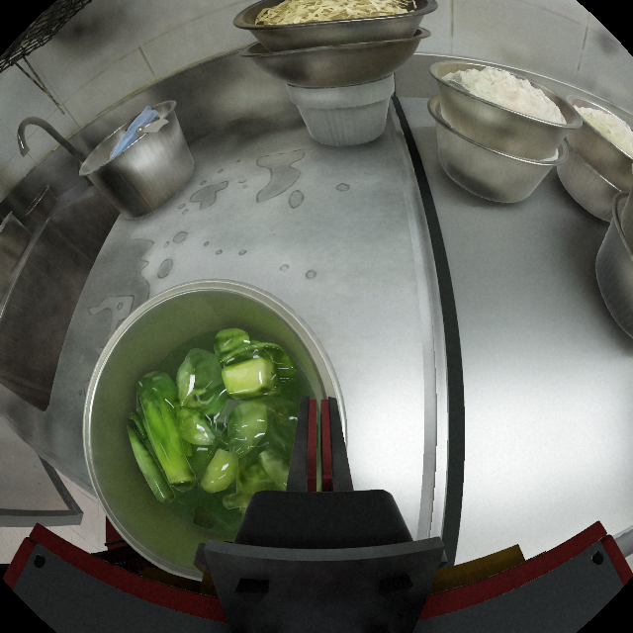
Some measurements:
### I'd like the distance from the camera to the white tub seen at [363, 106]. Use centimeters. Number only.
28.9

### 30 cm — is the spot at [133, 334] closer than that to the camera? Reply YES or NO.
YES

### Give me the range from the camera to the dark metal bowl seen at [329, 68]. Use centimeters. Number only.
21.7

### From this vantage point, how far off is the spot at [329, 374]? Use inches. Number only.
4.7

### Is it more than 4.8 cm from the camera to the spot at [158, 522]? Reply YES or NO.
YES

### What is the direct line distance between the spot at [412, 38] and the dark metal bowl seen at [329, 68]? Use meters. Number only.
0.098

